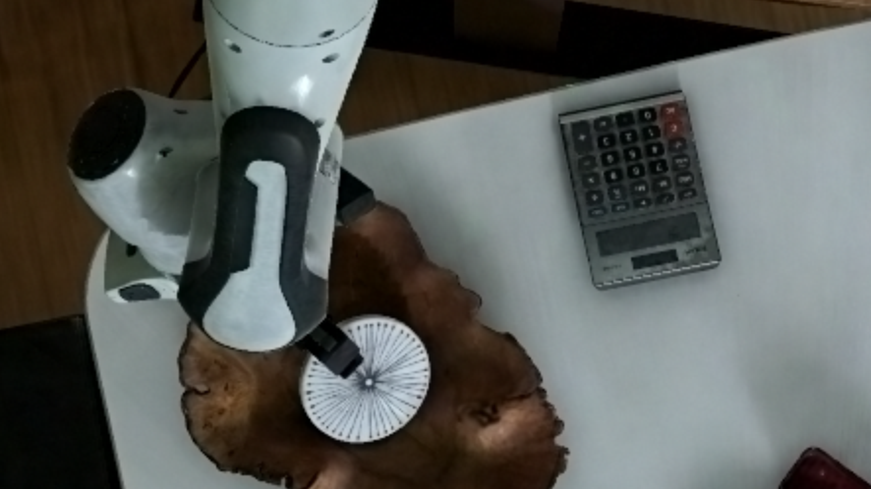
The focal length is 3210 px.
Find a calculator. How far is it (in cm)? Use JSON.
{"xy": [624, 167], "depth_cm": 252.3}
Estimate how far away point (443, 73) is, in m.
3.276
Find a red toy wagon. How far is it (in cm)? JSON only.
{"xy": [822, 468], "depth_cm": 247.7}
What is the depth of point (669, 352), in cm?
251.6
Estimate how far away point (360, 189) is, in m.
2.287
